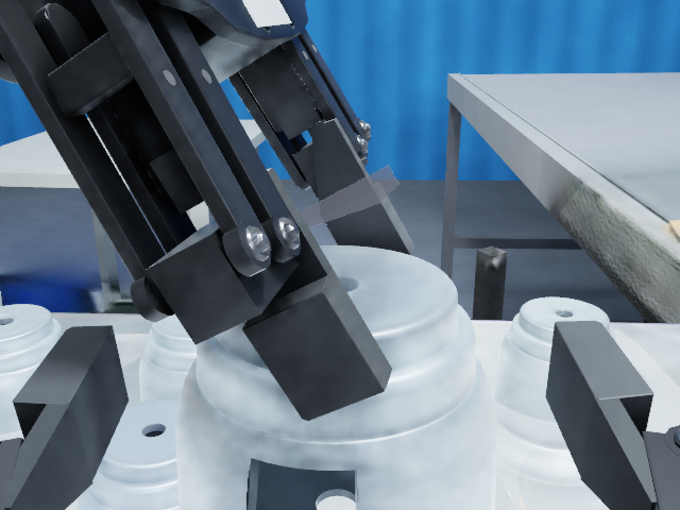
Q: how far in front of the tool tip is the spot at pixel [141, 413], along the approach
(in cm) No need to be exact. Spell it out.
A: fourteen centimetres
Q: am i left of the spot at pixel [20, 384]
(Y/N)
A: N
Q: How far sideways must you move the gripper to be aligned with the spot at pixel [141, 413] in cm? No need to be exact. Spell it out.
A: left: nine centimetres
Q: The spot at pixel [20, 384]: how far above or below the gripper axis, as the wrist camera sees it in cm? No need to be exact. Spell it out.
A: down: sixteen centimetres
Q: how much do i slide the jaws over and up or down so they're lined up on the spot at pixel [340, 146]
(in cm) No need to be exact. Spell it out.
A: right: zero centimetres, then up: two centimetres
